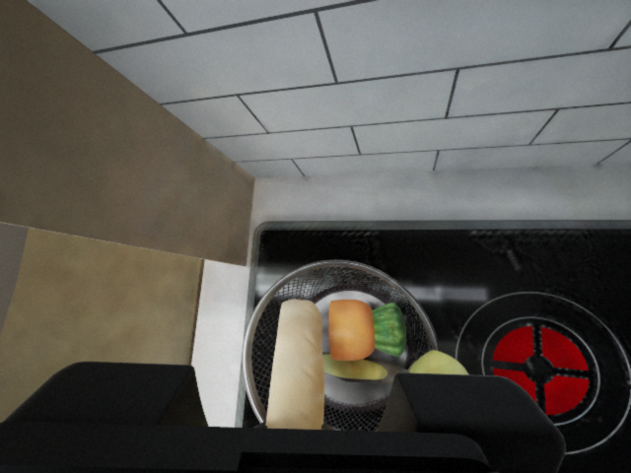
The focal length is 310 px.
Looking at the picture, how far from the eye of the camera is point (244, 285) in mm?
252

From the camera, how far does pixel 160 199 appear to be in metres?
0.164

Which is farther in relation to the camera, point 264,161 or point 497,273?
point 264,161

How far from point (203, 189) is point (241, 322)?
0.110 metres

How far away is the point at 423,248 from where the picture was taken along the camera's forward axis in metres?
0.216

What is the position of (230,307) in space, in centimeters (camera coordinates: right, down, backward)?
(-6.9, 5.8, -25.2)

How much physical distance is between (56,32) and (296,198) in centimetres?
16.6

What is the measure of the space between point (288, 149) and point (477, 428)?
0.191 m

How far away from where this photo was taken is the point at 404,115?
0.161 metres

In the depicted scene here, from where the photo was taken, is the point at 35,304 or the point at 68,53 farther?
the point at 35,304

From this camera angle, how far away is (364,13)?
10.3 cm

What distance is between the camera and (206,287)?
0.261 m

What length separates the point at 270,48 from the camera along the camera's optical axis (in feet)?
0.397

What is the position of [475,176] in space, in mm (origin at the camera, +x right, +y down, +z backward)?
(113, -42, -220)

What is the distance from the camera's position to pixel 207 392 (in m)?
0.244

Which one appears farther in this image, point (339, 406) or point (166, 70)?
point (339, 406)

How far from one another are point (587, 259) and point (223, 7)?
232 millimetres
